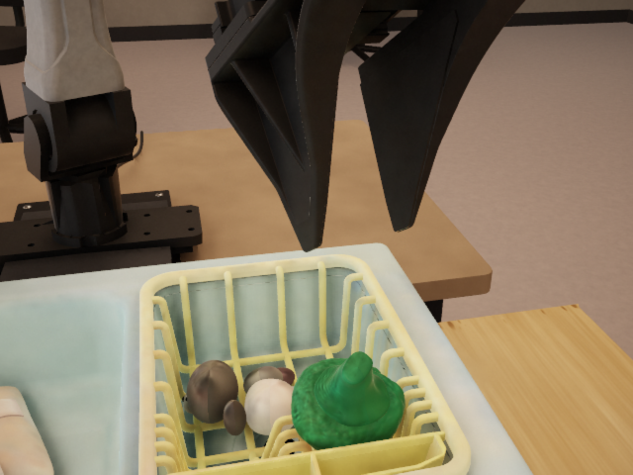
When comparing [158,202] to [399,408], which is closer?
[399,408]

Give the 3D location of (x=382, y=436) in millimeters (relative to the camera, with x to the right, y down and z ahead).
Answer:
(28, 86, 301)

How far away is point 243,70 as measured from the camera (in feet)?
0.867

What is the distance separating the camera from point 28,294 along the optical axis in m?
0.405

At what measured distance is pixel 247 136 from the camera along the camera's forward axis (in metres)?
0.284

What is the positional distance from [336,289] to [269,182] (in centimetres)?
41.6

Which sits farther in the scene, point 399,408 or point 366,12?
point 399,408

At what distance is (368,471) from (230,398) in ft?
0.321

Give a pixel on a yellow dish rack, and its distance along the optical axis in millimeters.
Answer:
[414, 451], 296 millimeters

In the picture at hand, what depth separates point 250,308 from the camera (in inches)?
16.82

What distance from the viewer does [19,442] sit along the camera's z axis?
356 millimetres

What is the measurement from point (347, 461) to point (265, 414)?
0.243 feet

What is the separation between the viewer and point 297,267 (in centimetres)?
42.2

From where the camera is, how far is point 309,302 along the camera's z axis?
1.423 feet

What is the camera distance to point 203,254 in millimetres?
676

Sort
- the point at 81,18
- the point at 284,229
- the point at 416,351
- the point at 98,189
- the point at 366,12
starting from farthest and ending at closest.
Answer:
the point at 284,229 > the point at 98,189 > the point at 81,18 > the point at 416,351 > the point at 366,12

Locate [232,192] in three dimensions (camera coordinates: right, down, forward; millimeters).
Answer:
(-96, -52, 807)

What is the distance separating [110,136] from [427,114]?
372mm

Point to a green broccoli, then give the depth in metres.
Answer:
(321, 401), 0.301 metres
